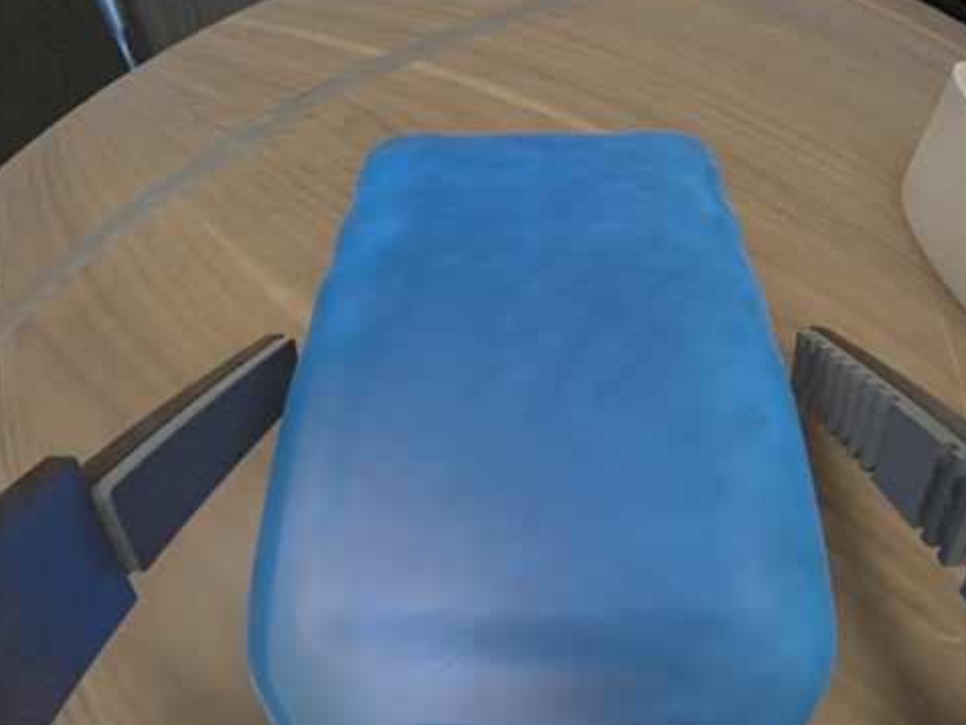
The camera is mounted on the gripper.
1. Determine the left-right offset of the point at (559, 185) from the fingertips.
0.003m right, roughly.
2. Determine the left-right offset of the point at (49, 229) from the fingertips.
0.208m left, roughly.
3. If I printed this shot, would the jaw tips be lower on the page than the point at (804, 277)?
Yes.
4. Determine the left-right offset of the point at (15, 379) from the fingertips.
0.168m left, roughly.
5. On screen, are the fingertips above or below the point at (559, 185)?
In the image, the fingertips are below the point at (559, 185).
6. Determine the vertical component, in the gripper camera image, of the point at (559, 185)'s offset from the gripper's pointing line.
Jog 0.029m up.
